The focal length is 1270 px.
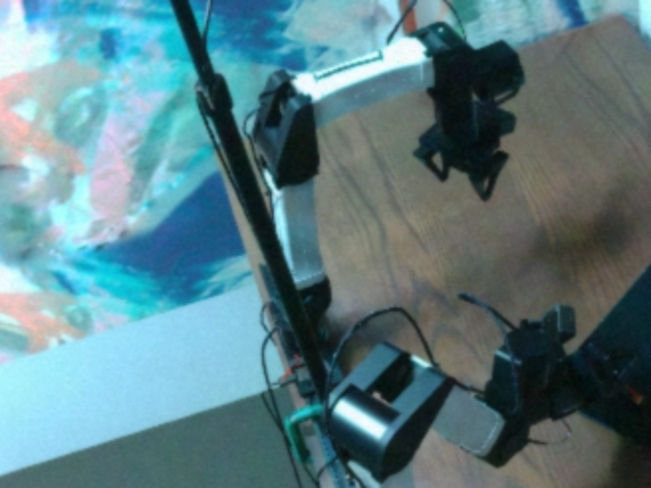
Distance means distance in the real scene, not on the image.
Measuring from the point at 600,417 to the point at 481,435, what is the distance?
35.0 cm

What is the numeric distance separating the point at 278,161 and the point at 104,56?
2.239 feet

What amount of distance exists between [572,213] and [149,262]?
2.945 feet

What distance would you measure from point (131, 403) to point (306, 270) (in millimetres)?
1125

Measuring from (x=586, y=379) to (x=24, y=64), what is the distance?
113.0 cm

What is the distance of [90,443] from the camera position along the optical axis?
2.865 metres

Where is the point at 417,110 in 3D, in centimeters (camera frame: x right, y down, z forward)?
(16.8, -24.4, 232.1)

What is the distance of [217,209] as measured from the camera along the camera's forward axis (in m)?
2.498

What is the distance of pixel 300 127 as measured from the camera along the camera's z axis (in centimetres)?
162.8

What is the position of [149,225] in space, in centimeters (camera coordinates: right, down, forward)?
(-34.6, -3.7, 248.3)

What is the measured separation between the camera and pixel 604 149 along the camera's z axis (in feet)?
7.065

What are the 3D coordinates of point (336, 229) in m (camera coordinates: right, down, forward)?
(0.018, -0.025, 2.143)

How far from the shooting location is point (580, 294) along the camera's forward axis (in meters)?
1.941

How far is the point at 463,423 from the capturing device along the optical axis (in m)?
1.440

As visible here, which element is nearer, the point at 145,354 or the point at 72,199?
the point at 72,199

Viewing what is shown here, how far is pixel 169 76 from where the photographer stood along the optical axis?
226.5 cm

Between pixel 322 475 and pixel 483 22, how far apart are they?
969 mm

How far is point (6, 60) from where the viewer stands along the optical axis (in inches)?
85.06

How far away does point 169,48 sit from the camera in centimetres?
222.6
